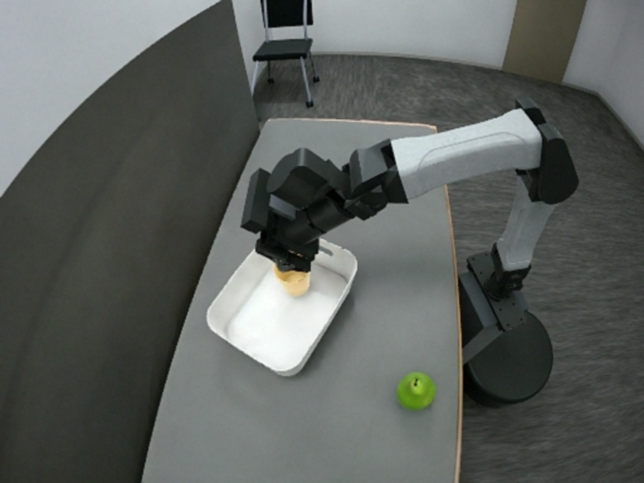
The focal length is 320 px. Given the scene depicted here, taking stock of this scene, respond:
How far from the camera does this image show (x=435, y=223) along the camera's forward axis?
79.4 cm

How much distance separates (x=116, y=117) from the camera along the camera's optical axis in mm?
443

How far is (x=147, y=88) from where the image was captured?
509mm

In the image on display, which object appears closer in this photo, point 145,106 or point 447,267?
point 145,106

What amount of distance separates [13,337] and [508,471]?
5.407ft

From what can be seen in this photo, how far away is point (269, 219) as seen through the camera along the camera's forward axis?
18.63 inches

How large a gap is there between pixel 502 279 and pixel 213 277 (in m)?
0.634

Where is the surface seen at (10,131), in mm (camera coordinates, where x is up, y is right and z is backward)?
(382, -1080, -697)

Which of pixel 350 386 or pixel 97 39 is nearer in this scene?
pixel 350 386

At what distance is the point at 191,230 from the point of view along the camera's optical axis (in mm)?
750

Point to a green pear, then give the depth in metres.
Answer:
(414,396), 0.490 metres

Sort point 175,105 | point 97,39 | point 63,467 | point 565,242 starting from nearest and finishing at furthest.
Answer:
point 63,467, point 175,105, point 97,39, point 565,242

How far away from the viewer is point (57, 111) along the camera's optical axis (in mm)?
894

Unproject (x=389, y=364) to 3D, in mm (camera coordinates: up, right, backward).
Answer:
(-241, 132, -594)

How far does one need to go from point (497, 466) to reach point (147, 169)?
1617mm

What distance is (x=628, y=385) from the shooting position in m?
1.069

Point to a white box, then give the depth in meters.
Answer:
[252,327], 0.653 meters

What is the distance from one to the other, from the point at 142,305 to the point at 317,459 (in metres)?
0.445

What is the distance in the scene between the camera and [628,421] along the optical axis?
95.3cm
